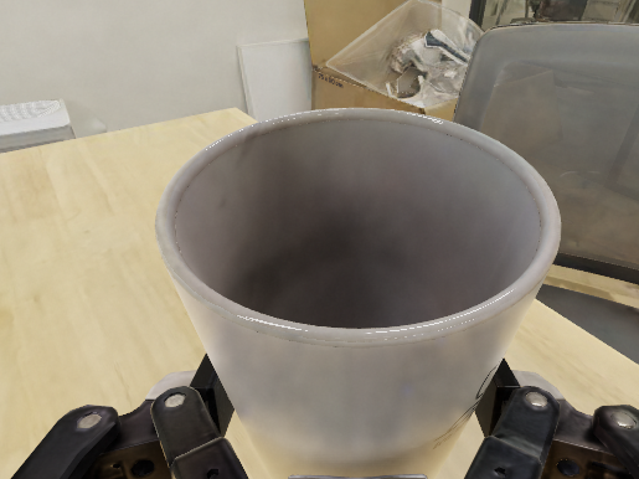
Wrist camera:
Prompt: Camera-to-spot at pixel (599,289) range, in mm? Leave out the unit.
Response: 1279

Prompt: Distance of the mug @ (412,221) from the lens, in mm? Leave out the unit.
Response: 134

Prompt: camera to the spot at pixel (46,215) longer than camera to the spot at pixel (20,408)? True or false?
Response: True

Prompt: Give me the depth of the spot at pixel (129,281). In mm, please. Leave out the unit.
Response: 342

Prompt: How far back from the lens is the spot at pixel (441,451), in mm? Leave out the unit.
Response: 103

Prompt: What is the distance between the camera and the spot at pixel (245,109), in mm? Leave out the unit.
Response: 1713

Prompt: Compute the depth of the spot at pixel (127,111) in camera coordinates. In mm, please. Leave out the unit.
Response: 1485

